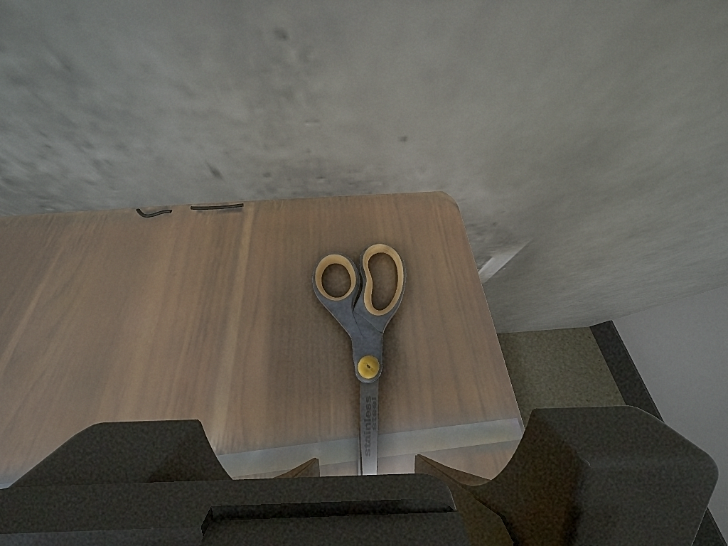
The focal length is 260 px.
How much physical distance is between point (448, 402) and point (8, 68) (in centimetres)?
35.6

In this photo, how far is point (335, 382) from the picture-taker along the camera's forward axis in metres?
0.198

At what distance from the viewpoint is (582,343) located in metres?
1.074

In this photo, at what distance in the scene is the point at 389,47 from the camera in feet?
0.528

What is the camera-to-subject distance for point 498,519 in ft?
0.182

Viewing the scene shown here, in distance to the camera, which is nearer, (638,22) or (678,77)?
(638,22)

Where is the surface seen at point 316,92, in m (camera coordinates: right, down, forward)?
(-0.034, -0.127, 0.181)

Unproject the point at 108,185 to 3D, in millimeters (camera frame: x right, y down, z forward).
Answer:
(-237, -82, 240)

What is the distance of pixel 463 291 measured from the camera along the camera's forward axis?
231 millimetres

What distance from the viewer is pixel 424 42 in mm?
160

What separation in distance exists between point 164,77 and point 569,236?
0.500 m

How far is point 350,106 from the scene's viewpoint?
0.191 meters

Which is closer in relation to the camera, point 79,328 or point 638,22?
point 638,22

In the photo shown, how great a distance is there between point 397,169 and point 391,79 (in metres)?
0.080

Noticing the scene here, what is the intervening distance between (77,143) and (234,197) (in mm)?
113

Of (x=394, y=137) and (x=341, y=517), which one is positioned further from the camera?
(x=394, y=137)

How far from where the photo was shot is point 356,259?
24.3cm
